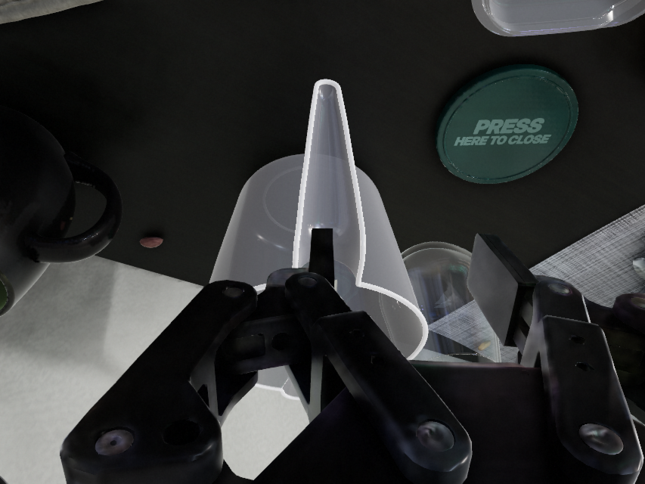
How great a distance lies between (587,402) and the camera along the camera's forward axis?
0.079 metres

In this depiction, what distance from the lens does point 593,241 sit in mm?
394

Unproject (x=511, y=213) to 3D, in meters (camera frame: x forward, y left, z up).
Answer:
(0.370, -0.147, 0.022)

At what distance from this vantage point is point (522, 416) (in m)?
0.085

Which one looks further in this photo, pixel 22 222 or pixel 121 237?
pixel 121 237

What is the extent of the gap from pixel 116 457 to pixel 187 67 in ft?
0.817

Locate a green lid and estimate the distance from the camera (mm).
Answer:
(481,143), 310 mm

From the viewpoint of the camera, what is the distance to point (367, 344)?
0.091 metres

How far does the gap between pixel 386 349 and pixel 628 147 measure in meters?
0.316

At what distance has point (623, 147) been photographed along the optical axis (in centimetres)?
32.3

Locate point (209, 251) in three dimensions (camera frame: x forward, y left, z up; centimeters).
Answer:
(39.9, 9.6, -0.8)

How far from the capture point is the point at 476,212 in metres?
0.368

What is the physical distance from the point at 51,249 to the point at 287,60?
0.552 feet

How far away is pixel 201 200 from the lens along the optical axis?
355 mm

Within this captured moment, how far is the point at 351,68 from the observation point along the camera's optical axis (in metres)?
0.277

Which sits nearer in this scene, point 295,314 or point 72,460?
point 72,460

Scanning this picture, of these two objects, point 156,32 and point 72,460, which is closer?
point 72,460

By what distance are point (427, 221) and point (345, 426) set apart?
0.308 meters
